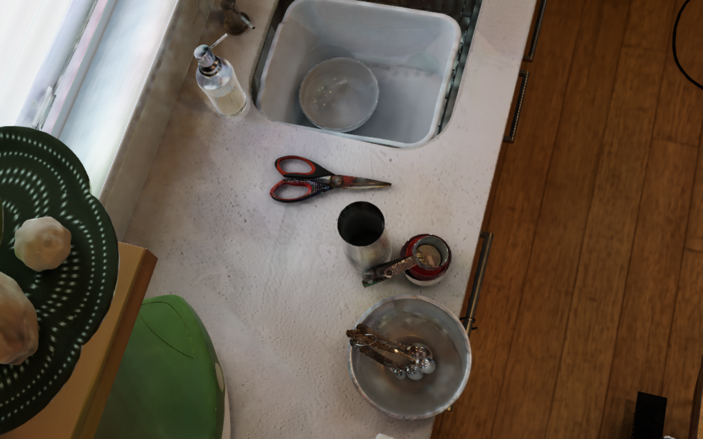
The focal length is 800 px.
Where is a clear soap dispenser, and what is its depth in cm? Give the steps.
Position in the image: (226, 90)
Edge pixels: (198, 85), (235, 73)
Size in the image = sqrt((235 - 198)^2 + (85 - 73)^2) = 39 px
Physical size ≈ 6.8 cm
Distance from the camera = focal length * physical size / size in the image = 800 * 6.8 / 39 = 139.5 cm
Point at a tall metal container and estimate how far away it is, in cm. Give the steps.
Position in the image: (358, 232)
Edge pixels: (341, 242), (386, 228)
Size in the image = sqrt((386 - 341)^2 + (242 - 228)^2) = 47 px
Physical size ≈ 7.7 cm
Distance from the camera = focal length * physical size / size in the image = 800 * 7.7 / 47 = 131.1 cm
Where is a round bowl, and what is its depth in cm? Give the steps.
Position in the image: (342, 89)
Edge pixels: (298, 95), (378, 95)
Size in the image = 378 - 298 = 80 px
Physical size ≈ 16.9 cm
Distance from the camera = focal length * physical size / size in the image = 800 * 16.9 / 80 = 169.0 cm
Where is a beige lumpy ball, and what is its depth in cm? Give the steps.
Position in the image: (51, 245)
Edge pixels: (42, 217), (42, 270)
Size in the image = 270 - 217 = 53 px
Physical size ≈ 4.8 cm
Distance from the camera = focal length * physical size / size in the image = 800 * 4.8 / 53 = 72.5 cm
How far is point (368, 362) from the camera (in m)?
1.311
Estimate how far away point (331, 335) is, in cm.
135.2
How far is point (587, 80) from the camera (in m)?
2.455
